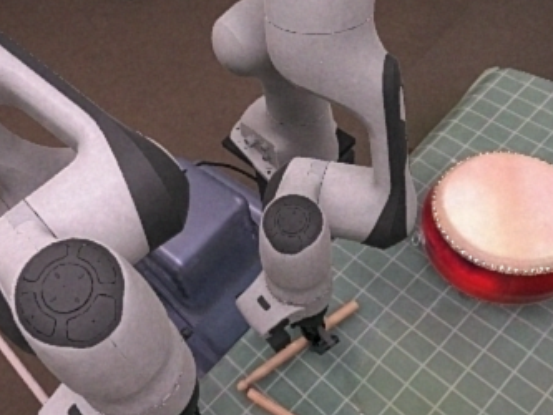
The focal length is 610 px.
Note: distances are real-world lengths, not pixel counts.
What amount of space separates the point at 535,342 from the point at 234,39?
24.85 inches

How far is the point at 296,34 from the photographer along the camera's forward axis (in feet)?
1.963

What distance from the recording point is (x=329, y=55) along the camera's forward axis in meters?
0.610

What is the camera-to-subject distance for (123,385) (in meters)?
0.393

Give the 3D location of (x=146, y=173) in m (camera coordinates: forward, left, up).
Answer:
(0.446, 0.097, 0.025)

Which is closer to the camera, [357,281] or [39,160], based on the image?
[39,160]

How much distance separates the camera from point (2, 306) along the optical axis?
0.405m

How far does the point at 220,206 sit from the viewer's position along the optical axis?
1.125m

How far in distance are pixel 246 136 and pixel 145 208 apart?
0.778 m

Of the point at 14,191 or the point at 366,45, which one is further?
the point at 14,191

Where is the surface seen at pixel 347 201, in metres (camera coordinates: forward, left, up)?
(0.754, -0.084, 0.007)

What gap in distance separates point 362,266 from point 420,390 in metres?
0.220

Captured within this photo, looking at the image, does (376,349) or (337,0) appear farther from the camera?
(376,349)

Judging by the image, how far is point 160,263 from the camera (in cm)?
108.5

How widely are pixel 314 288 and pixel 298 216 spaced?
11.3 centimetres

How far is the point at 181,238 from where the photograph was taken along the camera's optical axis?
1094 millimetres

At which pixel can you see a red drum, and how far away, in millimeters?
(490, 223), 942 millimeters

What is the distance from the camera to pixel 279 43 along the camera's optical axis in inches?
24.32
